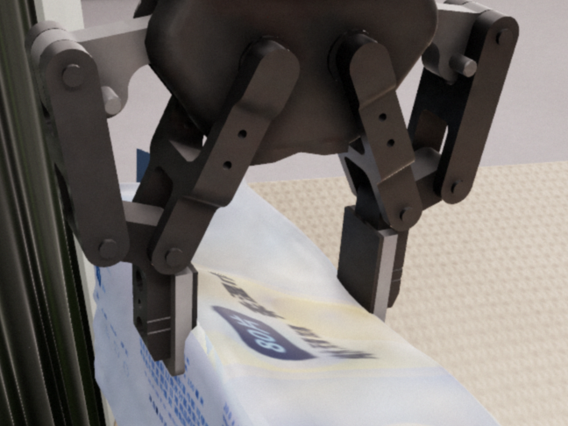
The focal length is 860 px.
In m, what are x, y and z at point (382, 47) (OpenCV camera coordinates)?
(0.025, -0.043, 0.222)

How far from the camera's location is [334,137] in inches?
9.39

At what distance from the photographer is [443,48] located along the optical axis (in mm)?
250

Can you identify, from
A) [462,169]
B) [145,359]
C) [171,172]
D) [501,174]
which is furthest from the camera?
[501,174]

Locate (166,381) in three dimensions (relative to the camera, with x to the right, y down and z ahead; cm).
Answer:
(-3.7, 5.3, 26.9)

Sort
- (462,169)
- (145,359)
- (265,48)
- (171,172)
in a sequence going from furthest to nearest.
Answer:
(145,359)
(462,169)
(171,172)
(265,48)

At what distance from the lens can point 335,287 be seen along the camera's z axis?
11.37 inches

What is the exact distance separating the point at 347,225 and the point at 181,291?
67 mm

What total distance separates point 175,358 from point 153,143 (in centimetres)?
6.3

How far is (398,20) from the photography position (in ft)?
0.76

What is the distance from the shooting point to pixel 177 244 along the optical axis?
23.0cm

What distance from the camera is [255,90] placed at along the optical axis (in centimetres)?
21.1

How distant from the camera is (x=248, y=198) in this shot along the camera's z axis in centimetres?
33.1

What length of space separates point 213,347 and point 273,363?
17 mm

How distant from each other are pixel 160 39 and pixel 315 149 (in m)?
0.06

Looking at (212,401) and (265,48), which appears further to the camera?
(212,401)

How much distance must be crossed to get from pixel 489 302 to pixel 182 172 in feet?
1.01

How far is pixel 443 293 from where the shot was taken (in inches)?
19.58

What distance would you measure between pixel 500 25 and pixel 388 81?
43 mm

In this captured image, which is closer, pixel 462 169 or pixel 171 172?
pixel 171 172

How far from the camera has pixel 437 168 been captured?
0.27 metres

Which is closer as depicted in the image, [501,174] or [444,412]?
[444,412]

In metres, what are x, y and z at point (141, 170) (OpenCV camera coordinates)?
(-0.063, -0.019, 0.379)
